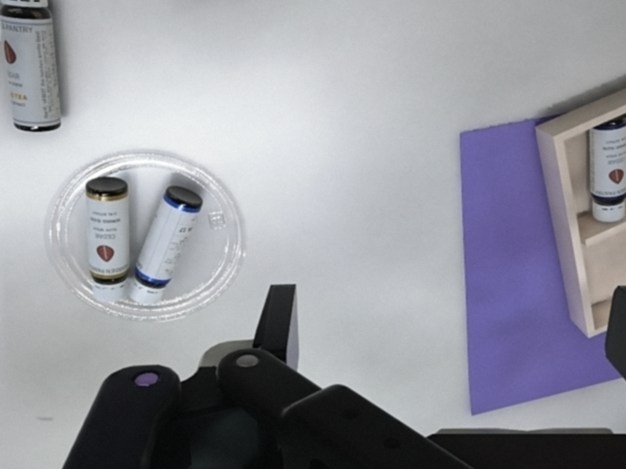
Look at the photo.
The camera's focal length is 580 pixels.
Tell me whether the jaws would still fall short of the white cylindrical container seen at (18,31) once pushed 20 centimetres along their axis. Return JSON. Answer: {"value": false}
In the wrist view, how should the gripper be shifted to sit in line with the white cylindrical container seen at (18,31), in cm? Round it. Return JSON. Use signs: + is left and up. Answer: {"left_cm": 19, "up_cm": 8}
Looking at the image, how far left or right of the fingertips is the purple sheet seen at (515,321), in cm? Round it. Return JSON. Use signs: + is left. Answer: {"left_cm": -11}
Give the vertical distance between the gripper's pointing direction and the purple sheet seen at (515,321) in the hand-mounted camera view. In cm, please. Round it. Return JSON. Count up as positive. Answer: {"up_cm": -15}
